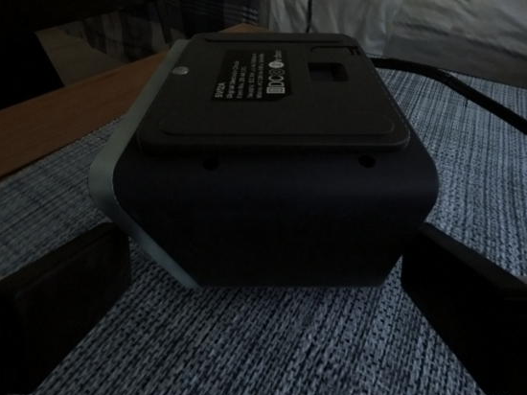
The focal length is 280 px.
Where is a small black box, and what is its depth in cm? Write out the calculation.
Pixel: (210, 125)
Endpoints: (93, 160), (434, 160)
Apparent span = 434 - 93 = 341 px
Real span: about 8.3 cm
Depth = focal length * real span / apparent span = 280 * 8.3 / 341 = 6.8 cm
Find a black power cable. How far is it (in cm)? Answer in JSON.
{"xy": [446, 77], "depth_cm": 10.5}
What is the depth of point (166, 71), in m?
0.104
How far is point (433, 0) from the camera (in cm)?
40.5
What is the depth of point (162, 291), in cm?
10.8
